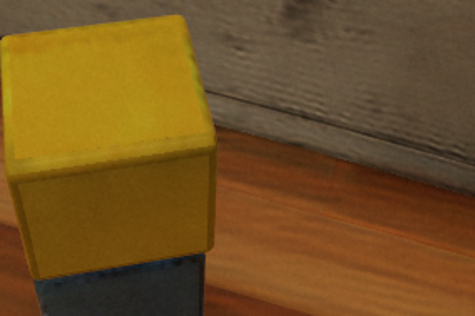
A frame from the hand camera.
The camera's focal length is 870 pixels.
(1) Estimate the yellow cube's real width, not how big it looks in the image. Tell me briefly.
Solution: Probably around 29 mm.
